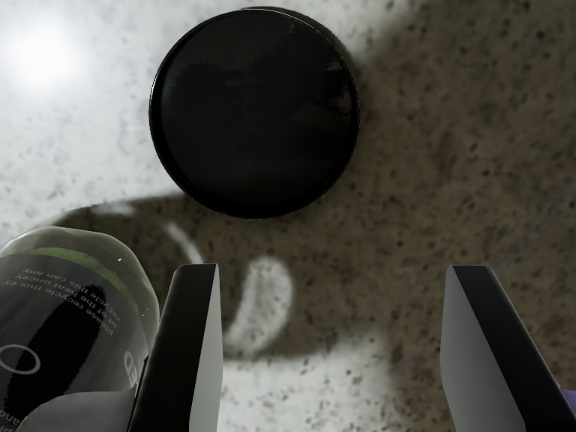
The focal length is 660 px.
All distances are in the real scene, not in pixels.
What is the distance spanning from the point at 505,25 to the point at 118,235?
0.547 ft

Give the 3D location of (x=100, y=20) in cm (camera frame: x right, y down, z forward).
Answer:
(-6.7, -7.0, 23.5)

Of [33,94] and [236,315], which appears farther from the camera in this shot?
[236,315]

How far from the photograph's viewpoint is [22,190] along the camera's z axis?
255 mm

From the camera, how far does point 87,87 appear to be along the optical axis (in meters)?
0.243

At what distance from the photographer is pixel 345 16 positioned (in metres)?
0.235

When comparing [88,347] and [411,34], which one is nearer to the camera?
[88,347]

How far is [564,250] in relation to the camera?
266 millimetres

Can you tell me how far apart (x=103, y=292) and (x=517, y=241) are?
16.2 centimetres

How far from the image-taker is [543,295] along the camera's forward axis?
0.895 feet

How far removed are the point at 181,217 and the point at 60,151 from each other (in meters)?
0.052

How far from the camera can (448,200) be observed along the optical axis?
0.259 m

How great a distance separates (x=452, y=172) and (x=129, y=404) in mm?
202

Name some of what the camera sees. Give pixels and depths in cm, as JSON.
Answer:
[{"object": "black lid", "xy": [269, 96], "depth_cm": 24.1}]

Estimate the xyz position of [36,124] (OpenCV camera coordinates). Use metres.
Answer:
(-0.095, -0.034, 0.247)

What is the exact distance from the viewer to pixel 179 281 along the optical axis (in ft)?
0.305

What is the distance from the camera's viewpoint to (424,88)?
0.800 feet
